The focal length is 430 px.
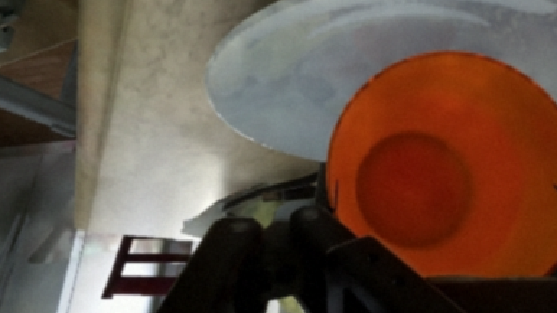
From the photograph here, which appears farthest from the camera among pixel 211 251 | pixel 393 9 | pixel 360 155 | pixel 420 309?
pixel 360 155

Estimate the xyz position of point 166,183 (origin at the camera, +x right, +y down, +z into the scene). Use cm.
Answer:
(-9.9, 2.4, 41.2)

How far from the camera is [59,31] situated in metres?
0.320

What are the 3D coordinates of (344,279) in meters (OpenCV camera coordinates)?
(0.014, 0.026, 0.094)

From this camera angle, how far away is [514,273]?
0.420ft

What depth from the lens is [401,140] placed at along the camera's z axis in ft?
0.681

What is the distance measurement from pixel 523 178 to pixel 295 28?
0.329ft

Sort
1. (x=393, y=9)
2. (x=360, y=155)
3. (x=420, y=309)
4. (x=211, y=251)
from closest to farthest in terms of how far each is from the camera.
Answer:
1. (x=420, y=309)
2. (x=211, y=251)
3. (x=393, y=9)
4. (x=360, y=155)

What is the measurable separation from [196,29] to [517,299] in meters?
0.147

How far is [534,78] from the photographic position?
178 mm

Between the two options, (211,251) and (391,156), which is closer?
(211,251)

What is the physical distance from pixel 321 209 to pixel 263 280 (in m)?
0.024

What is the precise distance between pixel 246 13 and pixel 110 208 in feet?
1.358

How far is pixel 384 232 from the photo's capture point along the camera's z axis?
20.4cm

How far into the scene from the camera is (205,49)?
192 mm

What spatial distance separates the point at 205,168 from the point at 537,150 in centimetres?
26.4

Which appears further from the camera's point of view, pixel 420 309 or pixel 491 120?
pixel 491 120

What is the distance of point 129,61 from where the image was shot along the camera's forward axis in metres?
0.206

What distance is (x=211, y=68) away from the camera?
6.74 inches

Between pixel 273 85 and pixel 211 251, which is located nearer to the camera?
pixel 211 251

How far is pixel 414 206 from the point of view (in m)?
0.203

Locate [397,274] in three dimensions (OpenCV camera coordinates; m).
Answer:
(0.024, 0.024, 0.086)

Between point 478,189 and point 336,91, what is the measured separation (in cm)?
8.1
